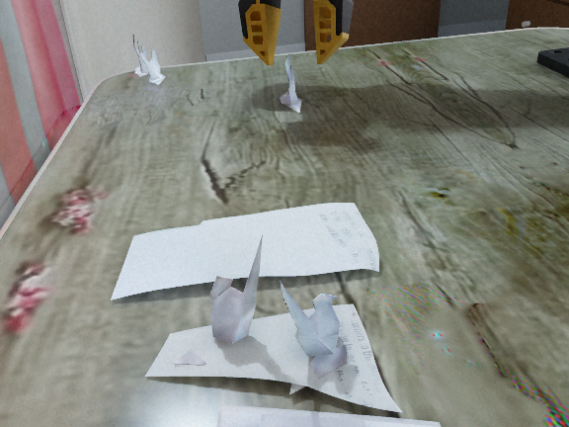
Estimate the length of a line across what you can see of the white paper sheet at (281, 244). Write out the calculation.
Actual span ≈ 15.0 cm
Opposite edges: (124, 261), (373, 235)
Span in the image = √((373 − 124)² + (261 − 235)²) = 250 px
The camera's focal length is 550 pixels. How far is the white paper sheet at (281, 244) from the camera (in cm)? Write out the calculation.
Distance = focal length × actual span ÷ span in the image = 550 × 15.0 ÷ 250 = 33.0 cm
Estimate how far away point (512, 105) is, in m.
0.498
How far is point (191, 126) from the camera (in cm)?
54.2
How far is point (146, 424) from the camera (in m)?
0.237
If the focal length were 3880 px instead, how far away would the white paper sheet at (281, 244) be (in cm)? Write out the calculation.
Distance = focal length × actual span ÷ span in the image = 3880 × 15.0 ÷ 250 = 232.8 cm
